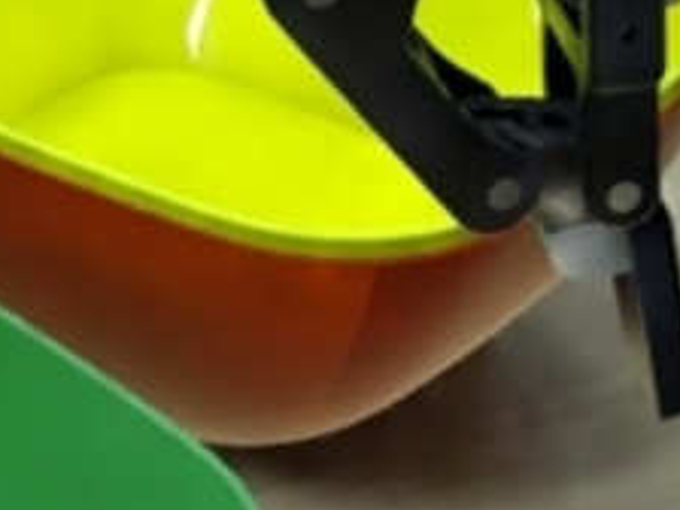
From the viewpoint of this photo, the spot at (584, 332) is 1078 millimeters away.
In camera coordinates, the spot at (299, 89) has a depth of 1114 millimeters.
The estimated depth of the spot at (362, 469) from the camera is 1028 millimeters.
